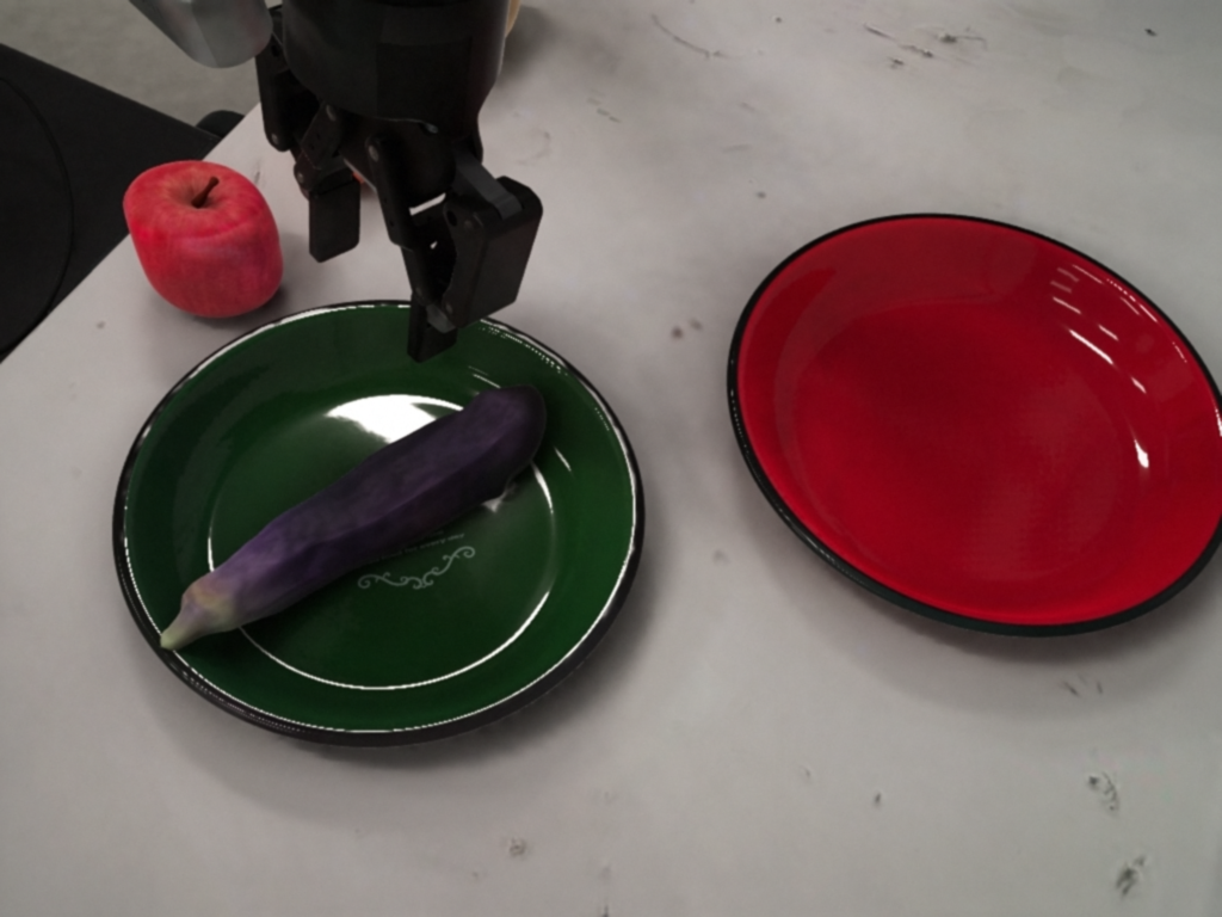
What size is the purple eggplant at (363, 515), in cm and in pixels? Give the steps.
Physical span ≈ 18.7 cm
Edge pixels: (169, 625), (546, 412)
Apparent span = √((546 - 169)² + (625 - 412)²) = 433 px
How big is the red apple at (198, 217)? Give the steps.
Physical span ≈ 7.6 cm
Edge pixels: (180, 161), (232, 316)
Apparent span = √((232 - 180)² + (316 - 161)²) = 163 px
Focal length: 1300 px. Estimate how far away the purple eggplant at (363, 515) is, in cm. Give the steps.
Depth = focal length × physical span / apparent span = 1300 × 18.7 / 433 = 56.1 cm
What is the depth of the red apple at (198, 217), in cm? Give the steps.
Depth = focal length × physical span / apparent span = 1300 × 7.6 / 163 = 60.6 cm
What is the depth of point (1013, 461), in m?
0.639
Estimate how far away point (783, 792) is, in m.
0.536
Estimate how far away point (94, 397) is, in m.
0.613
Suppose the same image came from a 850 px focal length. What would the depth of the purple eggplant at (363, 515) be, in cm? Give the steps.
Depth = focal length × physical span / apparent span = 850 × 18.7 / 433 = 36.7 cm
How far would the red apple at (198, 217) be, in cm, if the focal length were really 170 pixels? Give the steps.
Depth = focal length × physical span / apparent span = 170 × 7.6 / 163 = 7.9 cm
